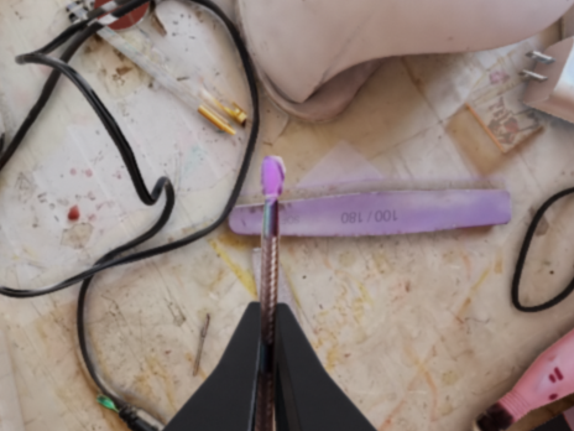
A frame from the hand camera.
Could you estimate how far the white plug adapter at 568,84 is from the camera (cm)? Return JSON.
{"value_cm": 22.6}
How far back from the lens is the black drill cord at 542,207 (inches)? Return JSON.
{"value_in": 10.0}
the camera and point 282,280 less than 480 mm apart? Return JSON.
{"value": true}
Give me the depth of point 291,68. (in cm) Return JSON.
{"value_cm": 20.2}
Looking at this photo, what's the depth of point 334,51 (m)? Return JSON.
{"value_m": 0.181}
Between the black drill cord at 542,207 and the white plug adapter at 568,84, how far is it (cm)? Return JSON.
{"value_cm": 7.5}
